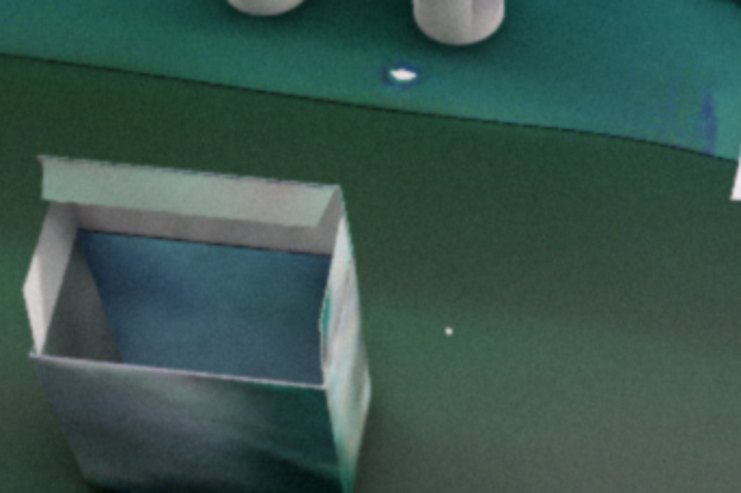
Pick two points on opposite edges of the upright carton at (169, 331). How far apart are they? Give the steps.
Physical size ≈ 13.5 cm
Opposite edges: (30, 318), (366, 351)
Size in the image = √((366 − 30)² + (351 − 318)²) = 338 px
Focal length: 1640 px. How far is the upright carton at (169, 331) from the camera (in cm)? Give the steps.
Distance = focal length × physical size ÷ size in the image = 1640 × 13.5 ÷ 338 = 65.5 cm
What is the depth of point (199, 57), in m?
0.846
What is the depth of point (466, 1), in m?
0.827
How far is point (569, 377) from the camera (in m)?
0.737
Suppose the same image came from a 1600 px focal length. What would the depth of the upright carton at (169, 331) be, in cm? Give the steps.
Distance = focal length × physical size ÷ size in the image = 1600 × 13.5 ÷ 338 = 63.9 cm
